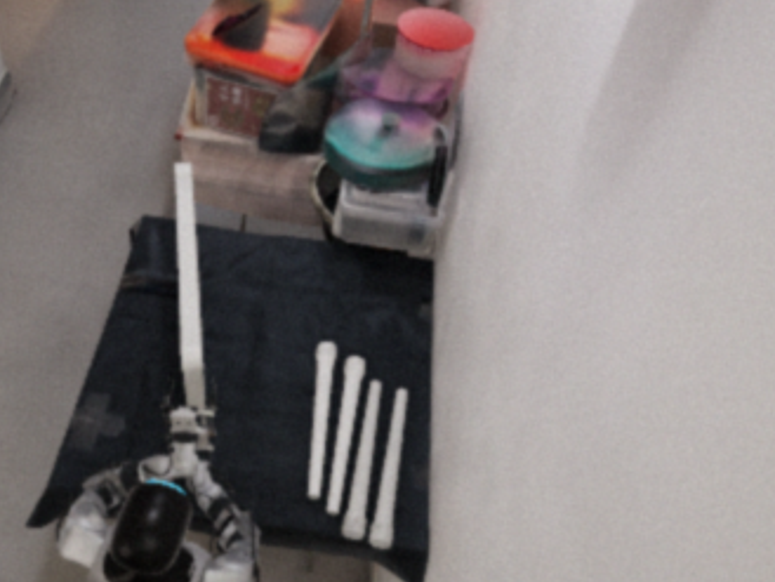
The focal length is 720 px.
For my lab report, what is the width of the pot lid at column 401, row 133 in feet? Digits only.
1.1
